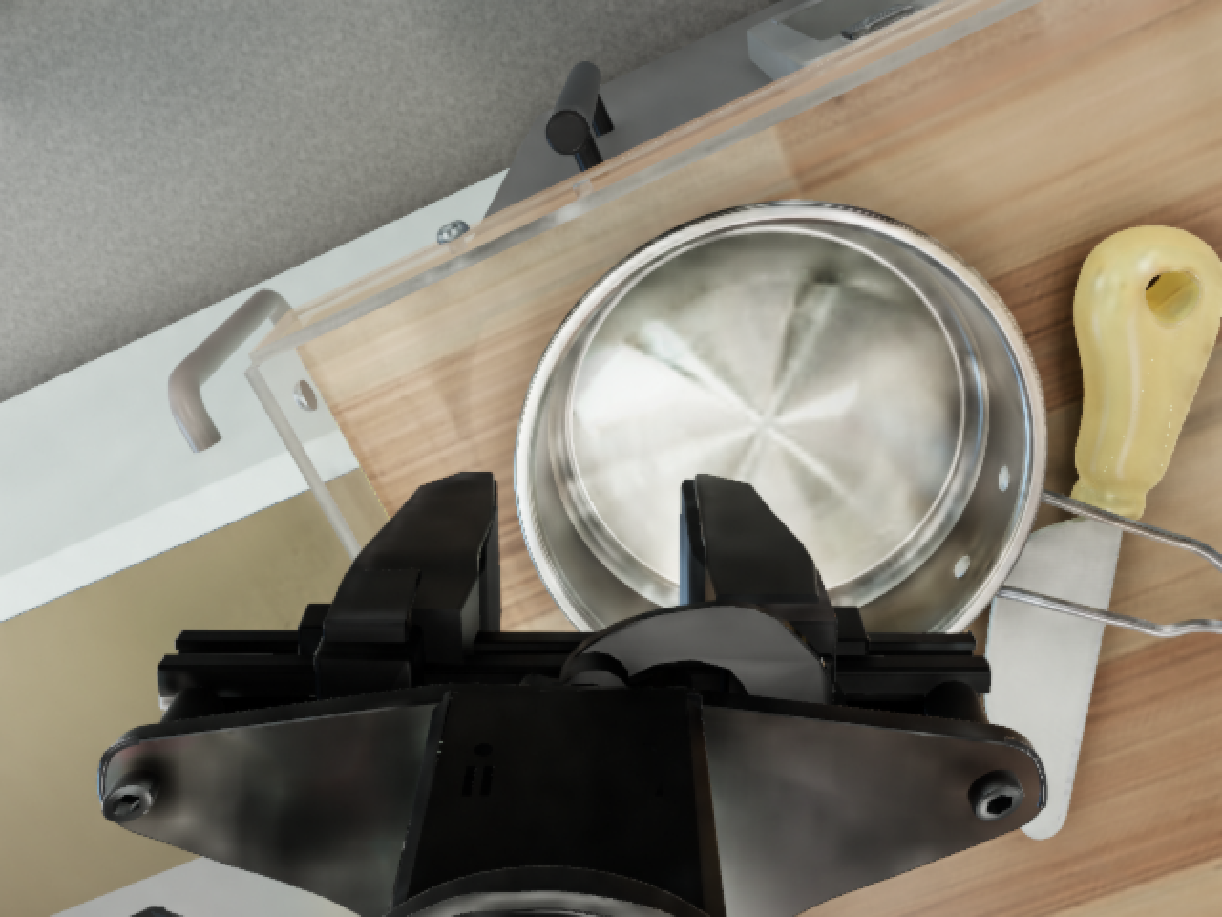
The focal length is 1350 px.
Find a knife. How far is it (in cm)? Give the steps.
Location: (1138, 377)
Edge pixels: (1081, 355), (1198, 384)
Apparent size = sqrt((1198 - 1081)^2 + (384 - 355)^2) = 121 px
Real size: about 2.2 cm
Depth = focal length * real size / apparent size = 1350 * 2.2 / 121 = 24.5 cm
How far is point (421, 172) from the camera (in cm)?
76.5
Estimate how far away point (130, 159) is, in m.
0.765
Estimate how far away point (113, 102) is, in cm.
75.3
